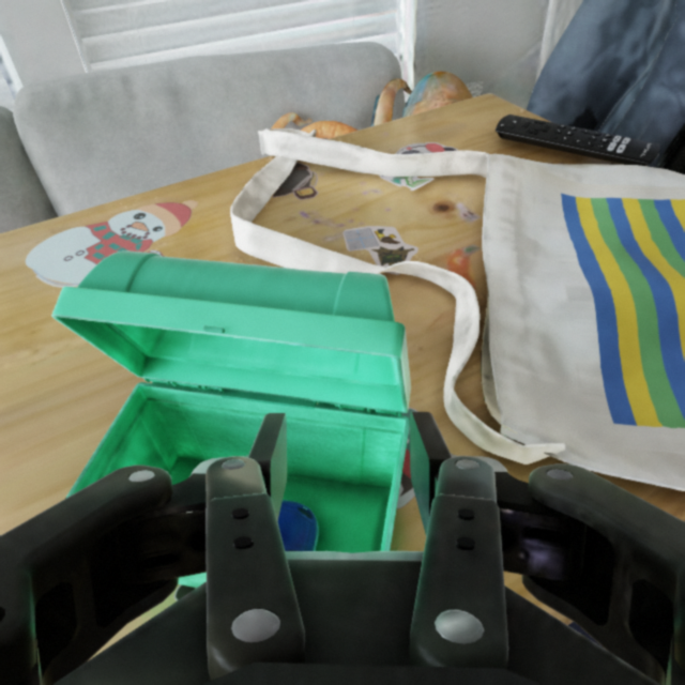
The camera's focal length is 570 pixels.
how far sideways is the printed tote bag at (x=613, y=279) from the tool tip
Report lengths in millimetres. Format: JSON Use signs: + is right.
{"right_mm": 190}
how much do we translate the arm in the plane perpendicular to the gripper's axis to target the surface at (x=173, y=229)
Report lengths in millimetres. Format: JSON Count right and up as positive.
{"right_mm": -152, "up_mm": 57}
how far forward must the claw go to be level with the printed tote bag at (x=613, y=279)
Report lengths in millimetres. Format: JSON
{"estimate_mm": 242}
